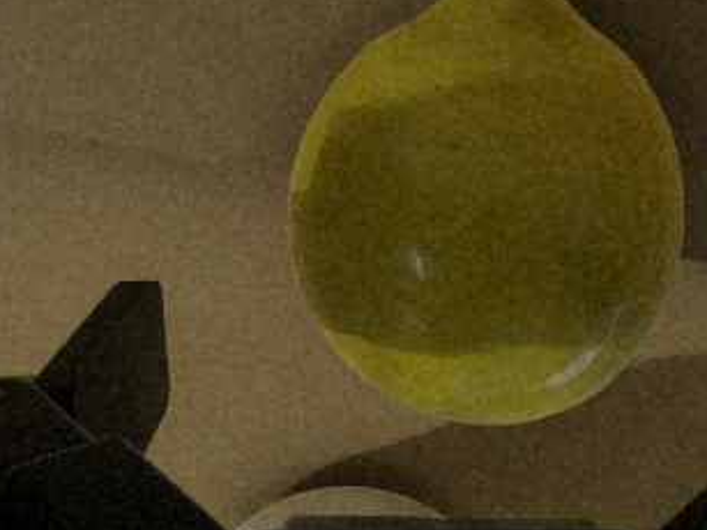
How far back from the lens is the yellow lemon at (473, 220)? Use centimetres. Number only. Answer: 15.1
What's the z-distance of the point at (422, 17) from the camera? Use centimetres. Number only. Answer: 17.1
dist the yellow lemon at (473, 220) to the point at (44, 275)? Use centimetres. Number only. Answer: 15.2
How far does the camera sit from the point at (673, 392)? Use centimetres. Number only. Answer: 26.8
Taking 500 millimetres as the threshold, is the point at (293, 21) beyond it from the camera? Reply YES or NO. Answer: NO
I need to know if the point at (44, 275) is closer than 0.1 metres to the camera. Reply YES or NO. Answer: NO
